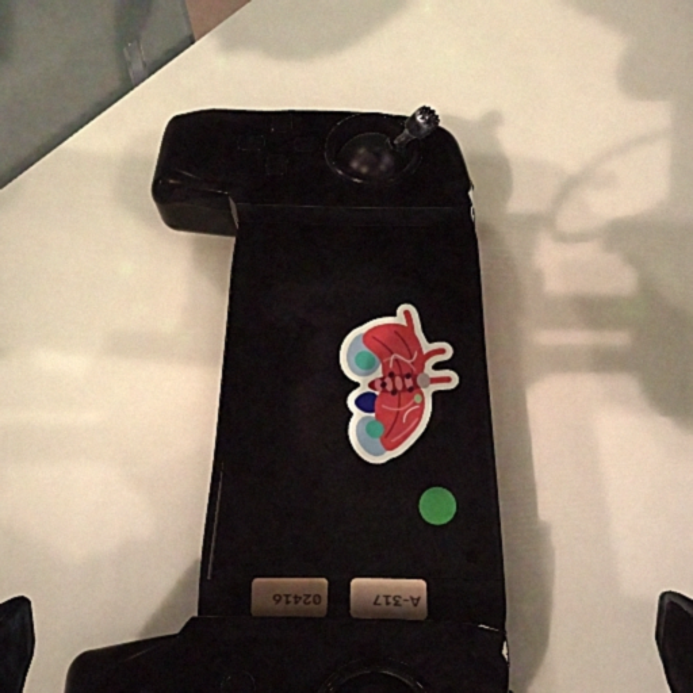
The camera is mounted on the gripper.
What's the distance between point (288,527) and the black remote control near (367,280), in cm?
8.1 centimetres
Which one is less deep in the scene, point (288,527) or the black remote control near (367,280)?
Point (288,527)
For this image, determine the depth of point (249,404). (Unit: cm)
20.1 centimetres
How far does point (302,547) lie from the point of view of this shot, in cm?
18.5 centimetres
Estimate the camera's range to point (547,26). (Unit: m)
0.312 metres
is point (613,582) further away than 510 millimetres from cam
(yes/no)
No
